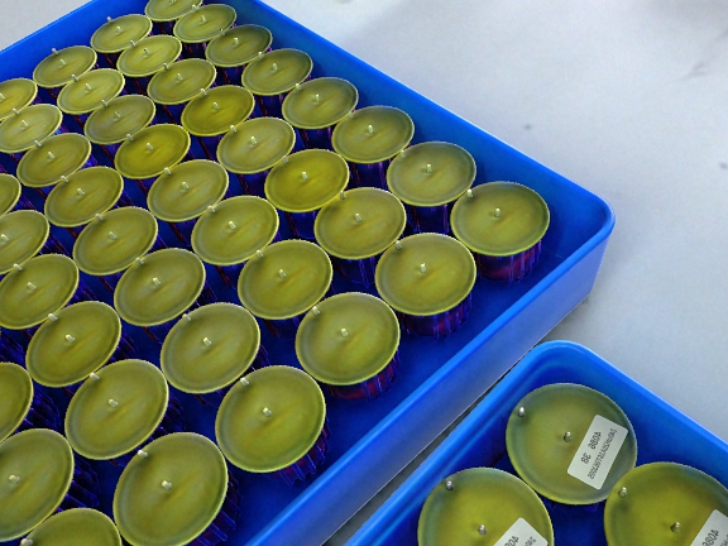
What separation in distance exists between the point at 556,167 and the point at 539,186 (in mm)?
54

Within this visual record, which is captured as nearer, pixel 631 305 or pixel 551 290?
pixel 551 290

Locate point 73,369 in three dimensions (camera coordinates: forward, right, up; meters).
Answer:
(0.227, -0.102, -0.034)

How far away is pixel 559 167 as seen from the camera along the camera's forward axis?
28.3cm

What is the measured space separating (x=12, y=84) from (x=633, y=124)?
32.2cm

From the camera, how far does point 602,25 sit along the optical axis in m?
0.337

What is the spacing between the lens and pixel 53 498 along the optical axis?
0.199 m

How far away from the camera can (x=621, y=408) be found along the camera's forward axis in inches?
7.34

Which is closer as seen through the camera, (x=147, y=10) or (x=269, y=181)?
(x=269, y=181)

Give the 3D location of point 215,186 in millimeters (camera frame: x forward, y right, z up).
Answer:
(271, -63, 37)

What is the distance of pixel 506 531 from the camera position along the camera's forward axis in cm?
16.9

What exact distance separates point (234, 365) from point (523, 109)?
0.189 m

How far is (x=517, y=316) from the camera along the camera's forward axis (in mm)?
199

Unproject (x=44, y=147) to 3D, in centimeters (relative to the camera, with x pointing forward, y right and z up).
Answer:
(30.9, -15.3, 6.0)

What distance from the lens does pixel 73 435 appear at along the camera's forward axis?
0.211 m

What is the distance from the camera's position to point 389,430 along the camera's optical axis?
0.185 metres

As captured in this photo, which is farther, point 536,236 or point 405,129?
point 405,129

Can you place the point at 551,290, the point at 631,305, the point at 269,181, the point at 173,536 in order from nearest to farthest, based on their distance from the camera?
the point at 173,536 < the point at 551,290 < the point at 631,305 < the point at 269,181

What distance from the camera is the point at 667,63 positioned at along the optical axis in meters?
0.310

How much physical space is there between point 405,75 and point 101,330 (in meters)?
0.203

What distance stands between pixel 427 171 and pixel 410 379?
83mm

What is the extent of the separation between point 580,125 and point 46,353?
246mm

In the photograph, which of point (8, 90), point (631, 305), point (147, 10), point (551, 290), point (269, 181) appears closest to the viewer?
point (551, 290)
